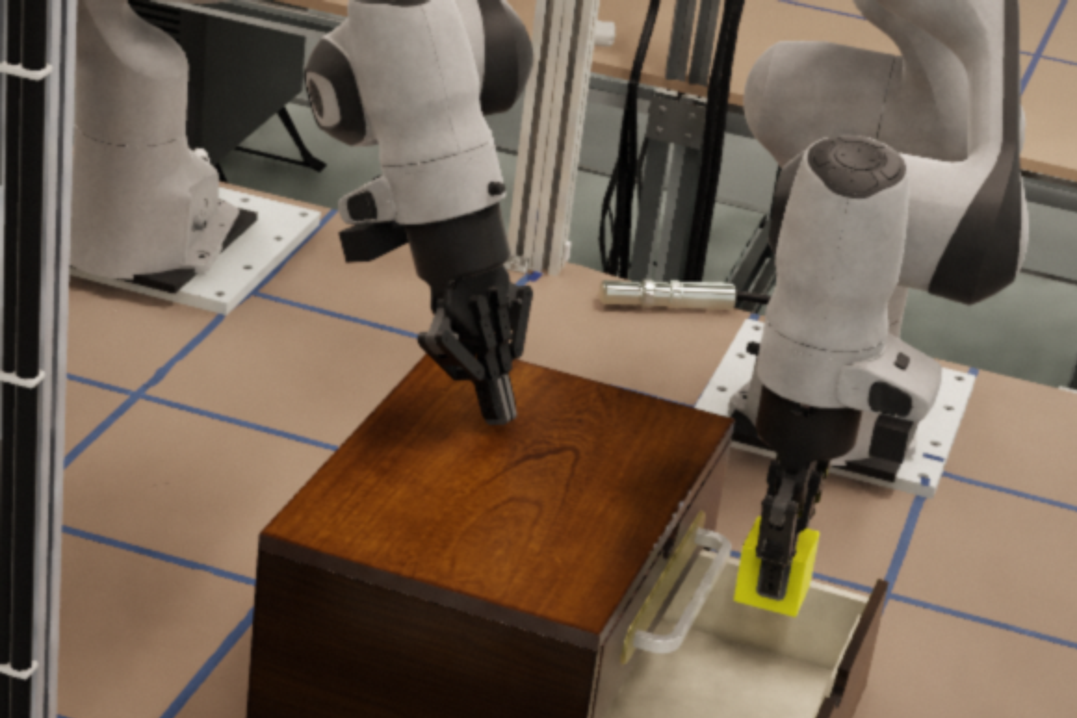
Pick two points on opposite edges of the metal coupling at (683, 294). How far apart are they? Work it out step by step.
Actual size ≈ 14.9 cm
Endpoints: (598, 292), (735, 296)
Apparent size = √((735 − 598)² + (296 − 292)²) = 137 px
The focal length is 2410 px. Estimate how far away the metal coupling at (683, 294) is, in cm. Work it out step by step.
Distance = focal length × actual size ÷ apparent size = 2410 × 14.9 ÷ 137 = 262.1 cm
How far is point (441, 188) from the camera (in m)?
1.806
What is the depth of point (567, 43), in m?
2.505
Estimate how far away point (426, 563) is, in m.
1.717
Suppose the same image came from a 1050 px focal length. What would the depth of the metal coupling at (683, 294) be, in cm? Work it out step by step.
Distance = focal length × actual size ÷ apparent size = 1050 × 14.9 ÷ 137 = 114.2 cm
